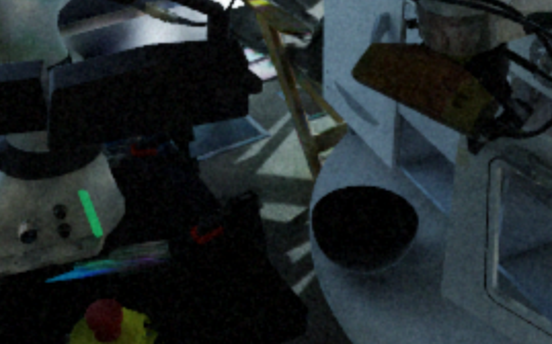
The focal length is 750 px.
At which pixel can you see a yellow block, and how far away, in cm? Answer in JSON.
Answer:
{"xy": [117, 338], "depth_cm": 81.6}

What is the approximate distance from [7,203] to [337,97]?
656 millimetres

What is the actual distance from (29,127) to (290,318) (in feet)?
1.74

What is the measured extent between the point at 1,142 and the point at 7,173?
0.124 ft

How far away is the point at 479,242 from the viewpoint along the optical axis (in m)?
0.91

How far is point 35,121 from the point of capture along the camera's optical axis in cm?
44.3

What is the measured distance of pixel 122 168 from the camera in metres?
1.13

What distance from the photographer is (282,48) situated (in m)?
2.32

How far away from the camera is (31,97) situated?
433mm

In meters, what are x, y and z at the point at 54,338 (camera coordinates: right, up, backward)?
(-0.259, -0.194, -0.889)

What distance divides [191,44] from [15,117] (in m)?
0.11

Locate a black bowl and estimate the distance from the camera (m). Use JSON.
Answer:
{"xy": [349, 236], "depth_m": 1.197}

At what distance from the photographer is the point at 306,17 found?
256.7 cm

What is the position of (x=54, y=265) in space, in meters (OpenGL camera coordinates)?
(-0.270, -0.113, -0.921)

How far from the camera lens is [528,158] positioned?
0.78 m

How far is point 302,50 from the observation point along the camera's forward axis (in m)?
2.27
